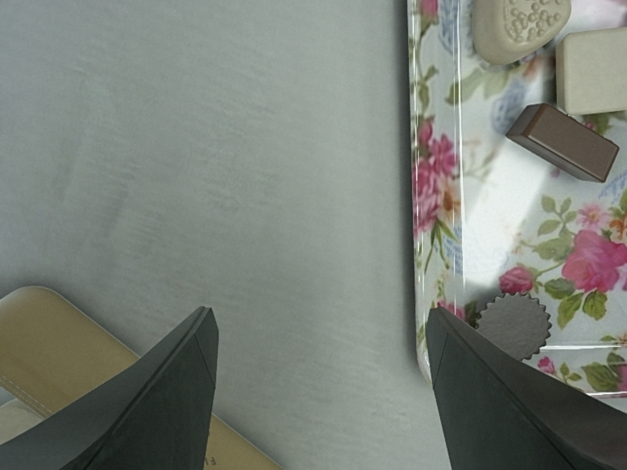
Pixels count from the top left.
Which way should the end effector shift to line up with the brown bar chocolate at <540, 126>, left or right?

Right

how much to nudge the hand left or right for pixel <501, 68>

7.1 centimetres to the right

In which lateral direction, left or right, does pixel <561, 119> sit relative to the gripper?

Right

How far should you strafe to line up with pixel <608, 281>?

11.7 centimetres to the right

